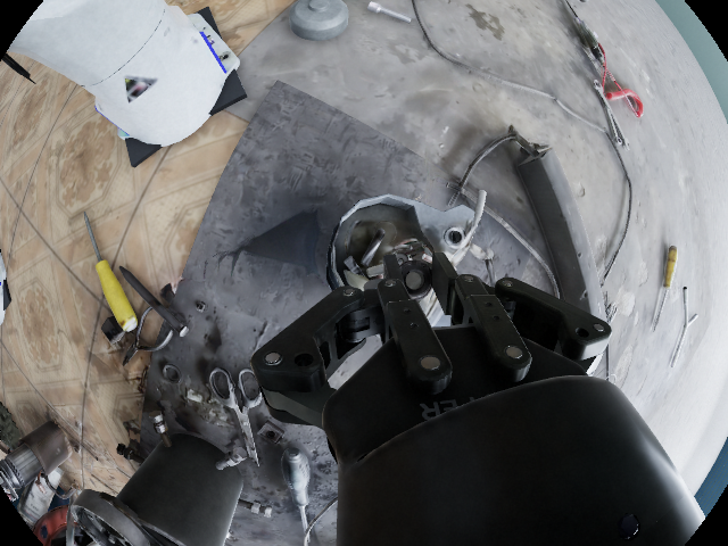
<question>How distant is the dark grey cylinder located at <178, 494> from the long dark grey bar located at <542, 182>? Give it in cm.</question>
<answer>About 55 cm apart.</answer>
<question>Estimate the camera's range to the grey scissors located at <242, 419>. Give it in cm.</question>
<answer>I'd say 30 cm.</answer>
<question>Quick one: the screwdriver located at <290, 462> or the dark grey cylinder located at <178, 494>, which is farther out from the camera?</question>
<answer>The screwdriver, by depth.</answer>
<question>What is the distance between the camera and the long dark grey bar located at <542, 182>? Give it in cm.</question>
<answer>I'd estimate 30 cm.</answer>
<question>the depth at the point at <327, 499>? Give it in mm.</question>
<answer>That's 326 mm.</answer>
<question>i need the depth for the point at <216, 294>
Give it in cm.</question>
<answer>The camera is 29 cm from the point at <216, 294>.</answer>
